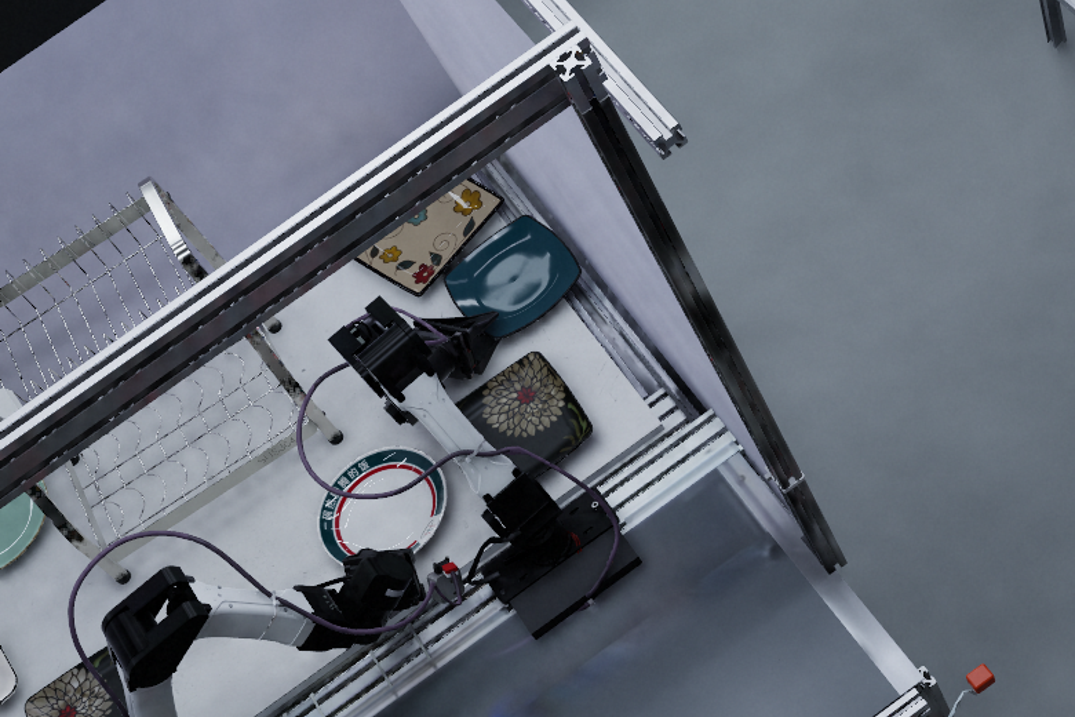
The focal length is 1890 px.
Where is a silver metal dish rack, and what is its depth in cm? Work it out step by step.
Location: (43, 501)
Edge pixels: (65, 536), (292, 375)
Span in the image = √((292 - 65)² + (536 - 375)²) = 278 px
Real span ≈ 40.2 cm
Distance = focal length · real span / span in the image = 1890 · 40.2 / 278 = 273.3 cm
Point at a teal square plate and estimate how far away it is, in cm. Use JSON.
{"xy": [492, 276], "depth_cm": 293.4}
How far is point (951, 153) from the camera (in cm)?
379.8
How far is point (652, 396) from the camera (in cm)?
276.7
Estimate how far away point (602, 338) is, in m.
2.841
